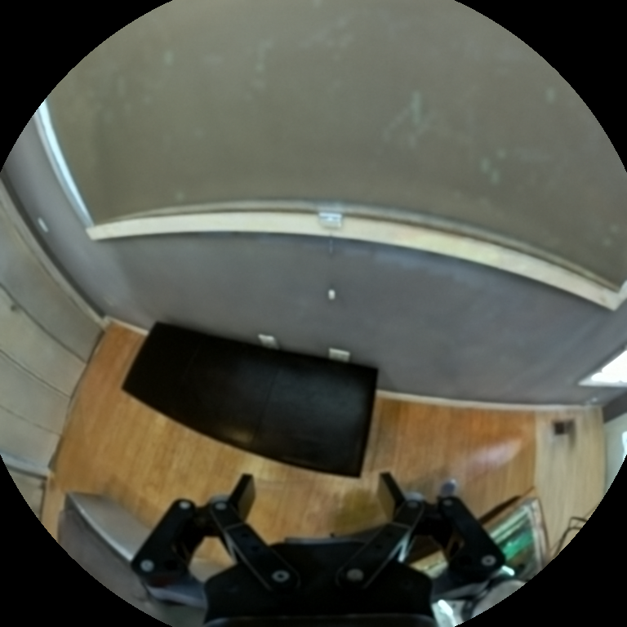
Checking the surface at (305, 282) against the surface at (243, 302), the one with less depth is the surface at (305, 282).
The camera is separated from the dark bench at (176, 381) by 0.883 m.
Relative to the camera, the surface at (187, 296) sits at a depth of 0.892 m.
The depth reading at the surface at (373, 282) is 0.582 m.
